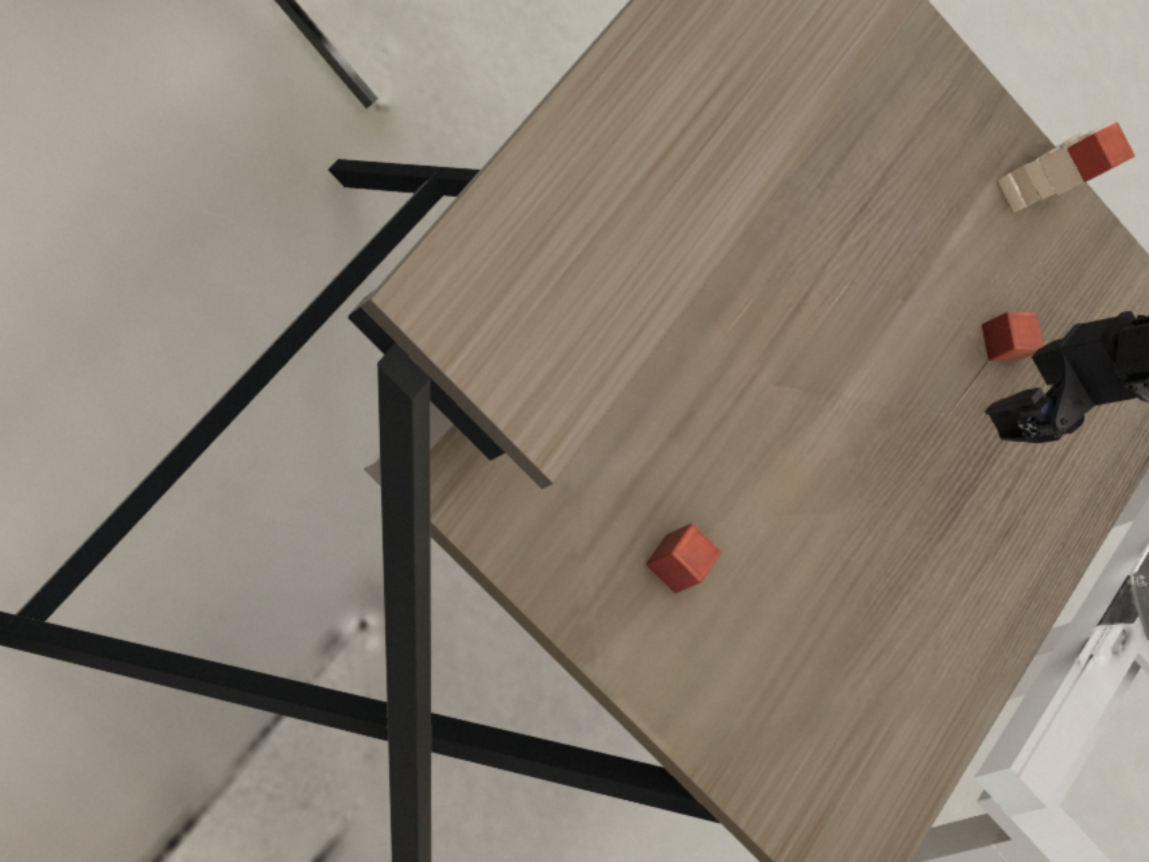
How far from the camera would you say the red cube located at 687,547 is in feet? 5.3
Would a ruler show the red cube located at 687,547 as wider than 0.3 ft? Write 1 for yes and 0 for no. 0
